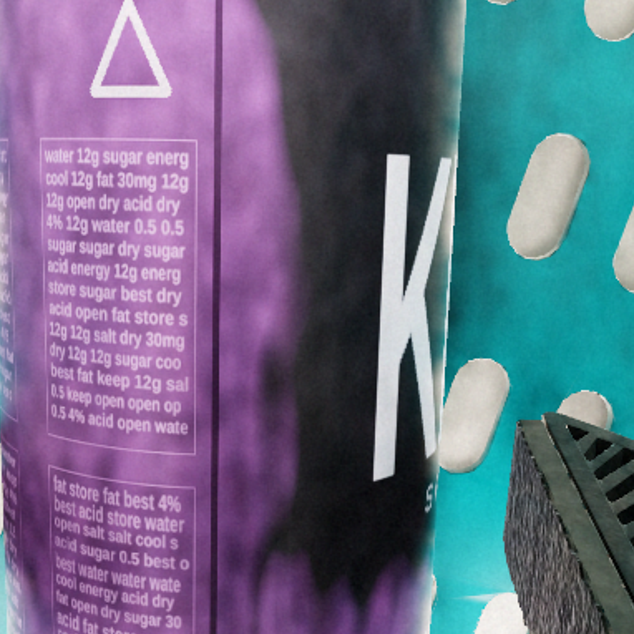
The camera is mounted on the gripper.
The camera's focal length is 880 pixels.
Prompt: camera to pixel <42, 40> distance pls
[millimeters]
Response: 85 mm.

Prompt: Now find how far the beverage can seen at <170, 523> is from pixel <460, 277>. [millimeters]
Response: 72 mm.

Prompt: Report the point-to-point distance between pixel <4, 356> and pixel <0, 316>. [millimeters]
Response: 5 mm.

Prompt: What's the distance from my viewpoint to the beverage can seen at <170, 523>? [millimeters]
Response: 88 mm.

